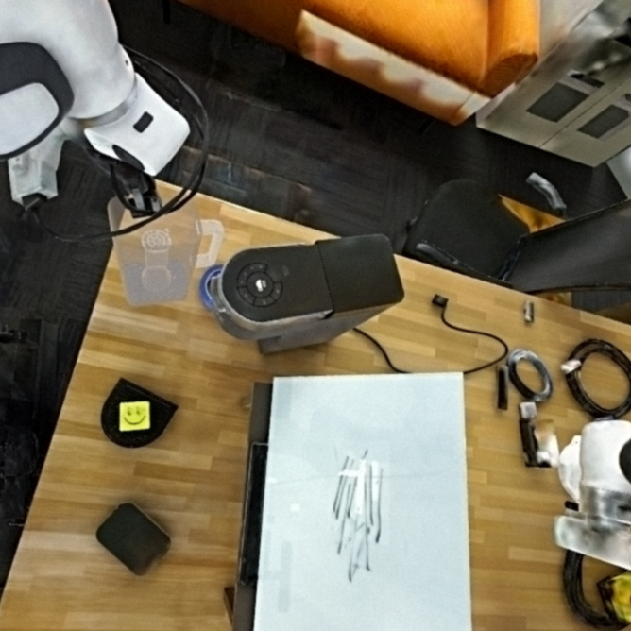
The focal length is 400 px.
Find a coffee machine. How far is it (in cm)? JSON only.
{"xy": [357, 284], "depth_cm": 62.5}
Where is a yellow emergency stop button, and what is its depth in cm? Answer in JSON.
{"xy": [622, 605], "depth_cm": 95.1}
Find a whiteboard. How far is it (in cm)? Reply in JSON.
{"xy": [360, 571], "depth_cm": 50.7}
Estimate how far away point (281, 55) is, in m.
2.005
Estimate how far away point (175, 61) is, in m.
1.812
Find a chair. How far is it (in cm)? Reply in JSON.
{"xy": [486, 232], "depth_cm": 150.9}
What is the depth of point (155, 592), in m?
0.717
